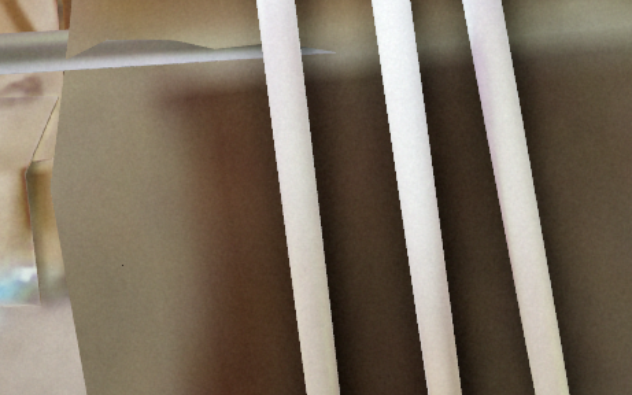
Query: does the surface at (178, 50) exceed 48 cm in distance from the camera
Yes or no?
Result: no
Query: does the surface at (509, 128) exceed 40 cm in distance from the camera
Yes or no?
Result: no
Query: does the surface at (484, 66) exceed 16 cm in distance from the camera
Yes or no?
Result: yes
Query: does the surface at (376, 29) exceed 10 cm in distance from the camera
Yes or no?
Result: yes
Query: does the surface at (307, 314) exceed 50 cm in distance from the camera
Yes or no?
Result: no
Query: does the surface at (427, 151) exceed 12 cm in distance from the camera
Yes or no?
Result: yes
